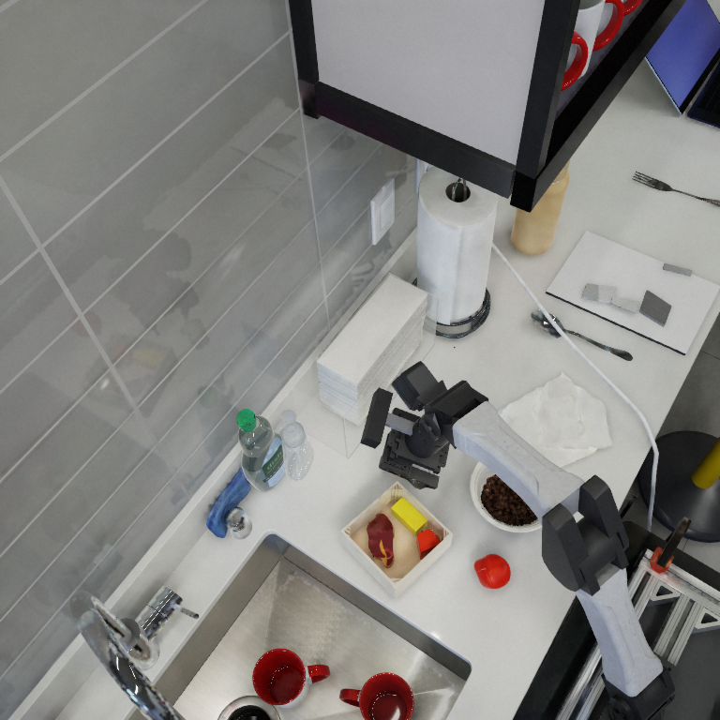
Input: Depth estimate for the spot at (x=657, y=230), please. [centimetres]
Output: 165 cm
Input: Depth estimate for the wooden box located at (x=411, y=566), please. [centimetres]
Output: 126 cm
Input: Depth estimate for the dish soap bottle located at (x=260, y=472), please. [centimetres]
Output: 127 cm
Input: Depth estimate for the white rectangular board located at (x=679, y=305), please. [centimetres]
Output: 153 cm
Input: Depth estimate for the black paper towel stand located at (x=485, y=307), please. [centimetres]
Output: 151 cm
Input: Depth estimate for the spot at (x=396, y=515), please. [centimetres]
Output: 129 cm
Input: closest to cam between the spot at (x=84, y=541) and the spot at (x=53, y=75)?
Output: the spot at (x=53, y=75)
